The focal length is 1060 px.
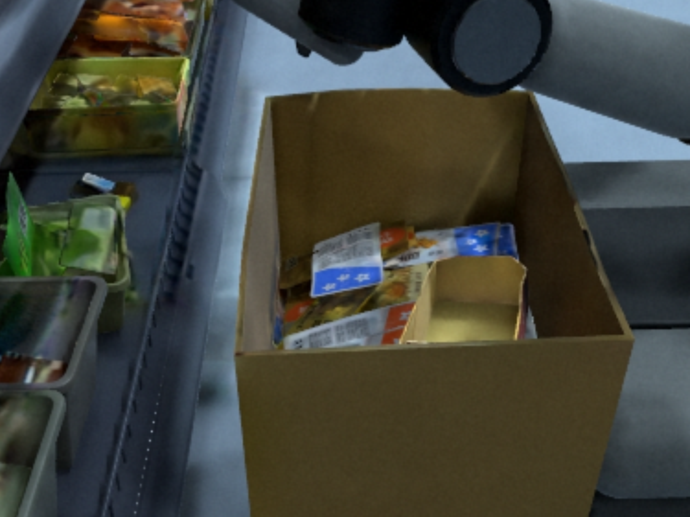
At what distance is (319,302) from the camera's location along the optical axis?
0.921m

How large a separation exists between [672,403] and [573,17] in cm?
42.3

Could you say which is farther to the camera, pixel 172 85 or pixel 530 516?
pixel 172 85

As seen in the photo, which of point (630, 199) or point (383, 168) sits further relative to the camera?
point (630, 199)

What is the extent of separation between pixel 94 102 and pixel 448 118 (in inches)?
22.29

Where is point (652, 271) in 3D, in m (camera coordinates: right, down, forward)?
(0.288, 0.012, 0.999)

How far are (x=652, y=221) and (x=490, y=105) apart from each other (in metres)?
0.245

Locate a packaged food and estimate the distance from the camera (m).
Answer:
(148,6), 1.493 m

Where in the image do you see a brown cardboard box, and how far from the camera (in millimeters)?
[490,505], 709 millimeters

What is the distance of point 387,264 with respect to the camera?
959mm

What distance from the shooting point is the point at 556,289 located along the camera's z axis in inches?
32.00

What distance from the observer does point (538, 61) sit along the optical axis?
535 millimetres

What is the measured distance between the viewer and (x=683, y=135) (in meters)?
0.592

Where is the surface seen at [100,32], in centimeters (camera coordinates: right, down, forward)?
(-33.0, -30.5, 143.6)

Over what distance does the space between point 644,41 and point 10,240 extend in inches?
23.47

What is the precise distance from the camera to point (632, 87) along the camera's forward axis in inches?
21.94

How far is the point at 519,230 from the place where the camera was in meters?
0.966

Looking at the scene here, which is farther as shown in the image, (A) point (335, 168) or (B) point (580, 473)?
(A) point (335, 168)

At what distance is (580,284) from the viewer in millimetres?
738
